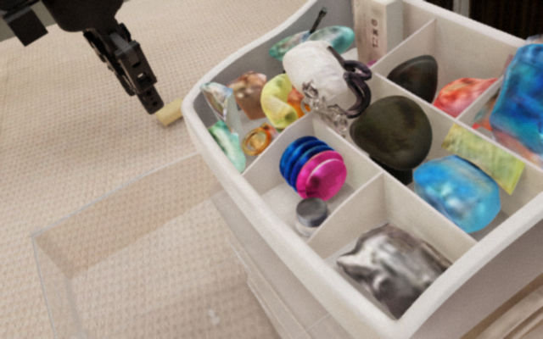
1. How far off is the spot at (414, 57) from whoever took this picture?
About 28.8 cm
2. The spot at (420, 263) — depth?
About 21.5 cm
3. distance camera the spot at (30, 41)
About 45.0 cm
